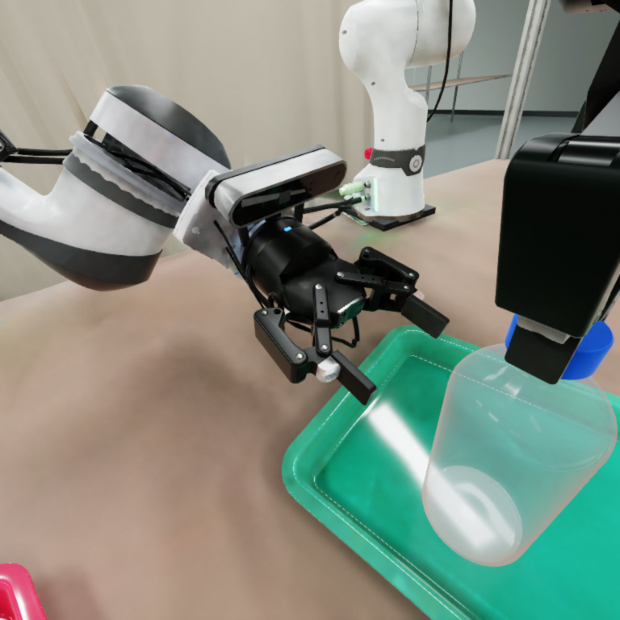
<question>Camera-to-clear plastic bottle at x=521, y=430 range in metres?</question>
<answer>0.149</answer>
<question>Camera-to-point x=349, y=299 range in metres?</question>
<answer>0.257</answer>
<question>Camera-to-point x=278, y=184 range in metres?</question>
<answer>0.221</answer>
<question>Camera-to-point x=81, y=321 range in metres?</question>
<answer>0.569</answer>
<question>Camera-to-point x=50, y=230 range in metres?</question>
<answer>0.249</answer>
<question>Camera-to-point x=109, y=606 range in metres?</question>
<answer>0.242</answer>
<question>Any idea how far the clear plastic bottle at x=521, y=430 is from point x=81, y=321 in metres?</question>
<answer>0.669</answer>
